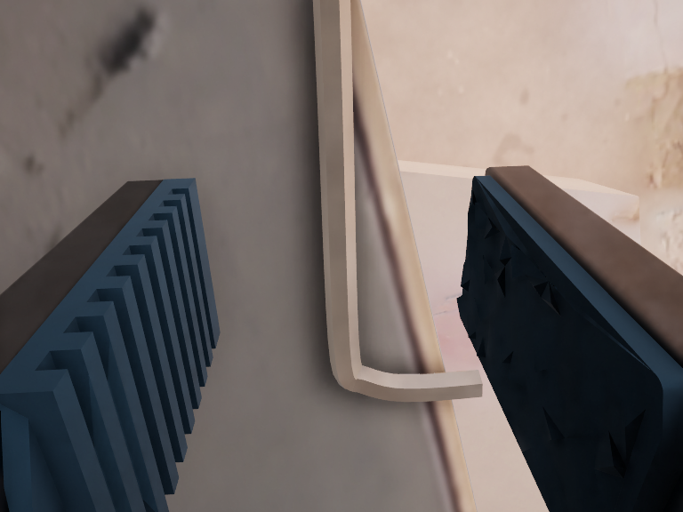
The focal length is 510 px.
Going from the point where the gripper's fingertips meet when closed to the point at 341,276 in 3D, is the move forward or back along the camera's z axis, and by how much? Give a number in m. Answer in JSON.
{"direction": "forward", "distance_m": 0.039}

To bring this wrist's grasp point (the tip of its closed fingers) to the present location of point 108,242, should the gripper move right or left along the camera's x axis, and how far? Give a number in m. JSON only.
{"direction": "left", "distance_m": 0.021}

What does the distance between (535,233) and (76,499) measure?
0.044 meters

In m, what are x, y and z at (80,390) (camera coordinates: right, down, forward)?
(-0.018, 0.009, 0.035)

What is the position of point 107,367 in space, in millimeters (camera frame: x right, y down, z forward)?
(-18, 8, 39)

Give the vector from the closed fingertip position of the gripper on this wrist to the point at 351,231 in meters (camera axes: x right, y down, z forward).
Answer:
(0.003, -0.005, 0.037)

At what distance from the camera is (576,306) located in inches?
1.59

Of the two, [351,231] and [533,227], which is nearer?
[533,227]

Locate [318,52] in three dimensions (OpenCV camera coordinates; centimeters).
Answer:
(-0.4, -3.9, 9.9)

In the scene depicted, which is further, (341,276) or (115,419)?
(341,276)

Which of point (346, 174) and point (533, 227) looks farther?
point (346, 174)

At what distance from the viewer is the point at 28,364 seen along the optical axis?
32 mm

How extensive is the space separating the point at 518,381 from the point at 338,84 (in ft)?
0.223

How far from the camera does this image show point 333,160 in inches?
4.05

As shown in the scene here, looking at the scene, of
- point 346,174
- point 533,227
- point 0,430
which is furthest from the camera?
point 346,174

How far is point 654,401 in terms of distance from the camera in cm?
3.1

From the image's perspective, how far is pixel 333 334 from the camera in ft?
0.375

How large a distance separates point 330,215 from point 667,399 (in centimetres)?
8.1

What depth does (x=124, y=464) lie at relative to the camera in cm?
3.9

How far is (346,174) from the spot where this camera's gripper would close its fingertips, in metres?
0.037

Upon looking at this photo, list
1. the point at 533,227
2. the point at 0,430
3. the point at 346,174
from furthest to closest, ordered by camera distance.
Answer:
the point at 346,174, the point at 533,227, the point at 0,430

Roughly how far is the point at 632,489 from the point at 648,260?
0.018m

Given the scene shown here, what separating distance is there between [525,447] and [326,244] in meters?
0.066

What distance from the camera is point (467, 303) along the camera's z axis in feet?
0.234

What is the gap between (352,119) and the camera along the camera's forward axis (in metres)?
0.103

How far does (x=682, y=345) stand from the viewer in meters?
0.032

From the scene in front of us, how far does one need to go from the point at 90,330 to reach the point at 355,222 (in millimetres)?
76
